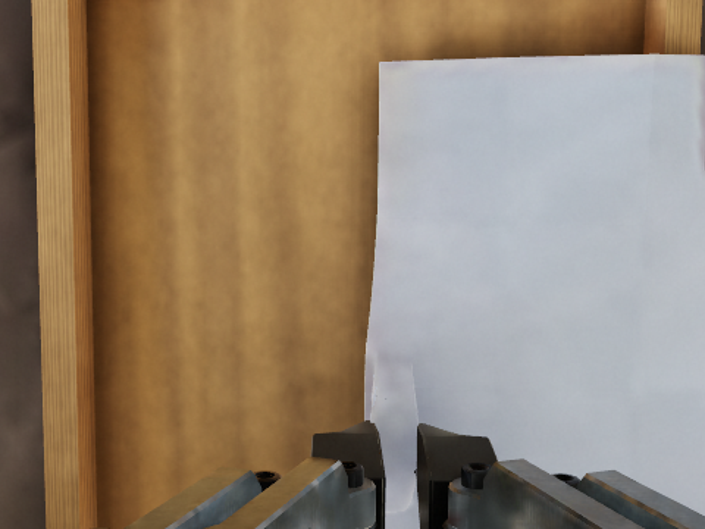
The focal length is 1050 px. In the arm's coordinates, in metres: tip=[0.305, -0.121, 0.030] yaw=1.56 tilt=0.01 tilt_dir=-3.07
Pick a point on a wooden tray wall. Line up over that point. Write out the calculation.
Wooden tray wall: pixel (68, 247)
Where the gripper would land: (387, 399)
Offset right in the picture: about -0.074 m
Offset up in the picture: about 0.039 m
Picture right, in the arm's axes = (cos(yaw), sin(yaw)) = (cos(1.56), sin(1.56)) = (0.011, 1.000)
Picture up, in the arm's axes = (-sin(yaw), cos(yaw)) = (-1.000, 0.011)
Move = offset right * picture right + offset up * picture up = -0.074 * (0.011, 1.000) + 0.039 * (-1.000, 0.011) = (-0.040, -0.074) m
New position = tip + move = (0.305, -0.121) + (-0.040, -0.074) = (0.265, -0.195) m
Length of the move = sqrt((-0.040)^2 + (-0.074)^2) = 0.084 m
Already lined up (within 0.02 m)? 0.084 >= 0.02, so no
